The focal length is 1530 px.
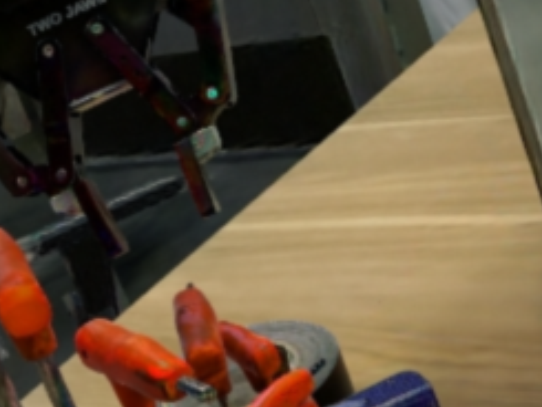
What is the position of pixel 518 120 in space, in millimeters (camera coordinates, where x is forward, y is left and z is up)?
(988, -157, 53)

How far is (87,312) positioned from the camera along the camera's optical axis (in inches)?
67.03

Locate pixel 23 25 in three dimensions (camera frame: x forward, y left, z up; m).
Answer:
(0.703, 0.115, 0.082)

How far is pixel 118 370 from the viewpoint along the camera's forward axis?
595 mm

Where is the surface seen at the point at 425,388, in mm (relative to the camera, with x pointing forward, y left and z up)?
(729, -72, -86)

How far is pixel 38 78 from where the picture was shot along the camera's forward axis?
2.288 feet

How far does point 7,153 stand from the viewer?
70.2 centimetres

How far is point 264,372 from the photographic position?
2.257 ft

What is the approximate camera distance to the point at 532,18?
3.214 feet

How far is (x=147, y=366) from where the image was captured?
22.70 inches

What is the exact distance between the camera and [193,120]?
694mm

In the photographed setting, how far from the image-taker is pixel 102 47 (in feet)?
2.273

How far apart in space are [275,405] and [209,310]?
0.255 ft
